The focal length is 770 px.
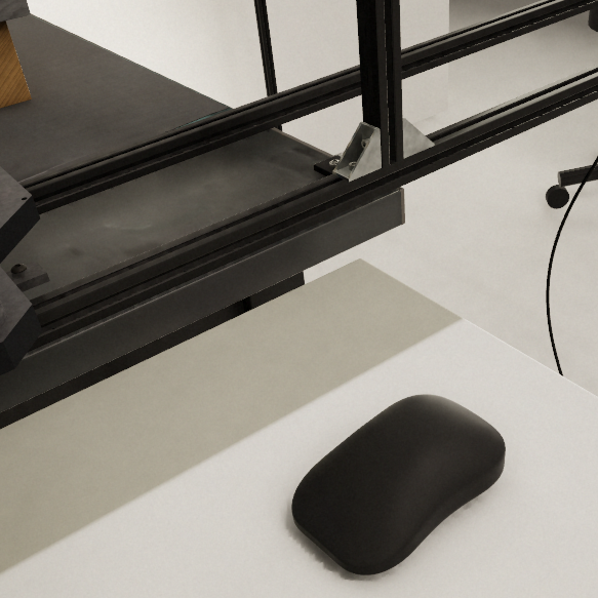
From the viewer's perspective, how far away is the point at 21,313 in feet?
1.302

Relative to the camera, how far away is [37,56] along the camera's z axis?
945 millimetres

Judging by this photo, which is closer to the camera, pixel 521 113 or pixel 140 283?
pixel 140 283

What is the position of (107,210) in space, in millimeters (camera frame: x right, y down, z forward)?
(-142, -64, 586)

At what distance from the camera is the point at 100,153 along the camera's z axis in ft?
2.221

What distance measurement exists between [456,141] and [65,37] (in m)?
0.622

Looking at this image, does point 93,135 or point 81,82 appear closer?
point 93,135

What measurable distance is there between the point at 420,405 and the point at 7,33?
62.8 centimetres

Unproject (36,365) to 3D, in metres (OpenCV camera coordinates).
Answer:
(-0.151, 0.039, 0.445)

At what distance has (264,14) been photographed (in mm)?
1809

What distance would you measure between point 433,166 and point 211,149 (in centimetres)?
19.0

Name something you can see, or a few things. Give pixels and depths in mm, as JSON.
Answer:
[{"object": "computer mouse", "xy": [377, 481], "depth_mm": 311}]

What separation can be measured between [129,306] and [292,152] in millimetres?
228

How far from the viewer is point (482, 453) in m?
0.322

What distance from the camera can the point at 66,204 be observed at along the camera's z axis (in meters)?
0.601

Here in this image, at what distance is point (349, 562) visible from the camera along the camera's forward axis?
0.301m

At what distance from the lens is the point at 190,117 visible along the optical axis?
72.4cm

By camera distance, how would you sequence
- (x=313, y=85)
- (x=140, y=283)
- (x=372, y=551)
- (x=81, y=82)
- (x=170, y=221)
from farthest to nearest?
1. (x=81, y=82)
2. (x=313, y=85)
3. (x=170, y=221)
4. (x=140, y=283)
5. (x=372, y=551)
